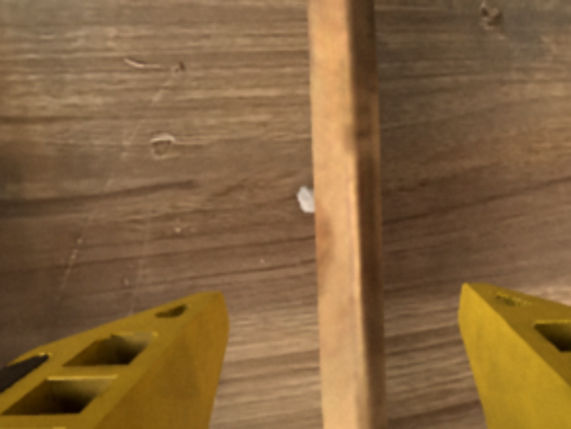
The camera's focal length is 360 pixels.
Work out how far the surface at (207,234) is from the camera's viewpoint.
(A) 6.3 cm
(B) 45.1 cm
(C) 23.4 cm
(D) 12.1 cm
(C) 23.4 cm

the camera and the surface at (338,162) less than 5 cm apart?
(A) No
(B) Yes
(A) No

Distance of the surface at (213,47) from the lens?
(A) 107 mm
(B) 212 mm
(B) 212 mm

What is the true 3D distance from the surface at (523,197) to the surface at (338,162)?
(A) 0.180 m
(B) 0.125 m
(A) 0.180 m

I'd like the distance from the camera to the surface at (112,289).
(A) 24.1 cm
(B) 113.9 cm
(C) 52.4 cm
(A) 24.1 cm

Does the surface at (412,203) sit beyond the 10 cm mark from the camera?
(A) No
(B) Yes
(B) Yes

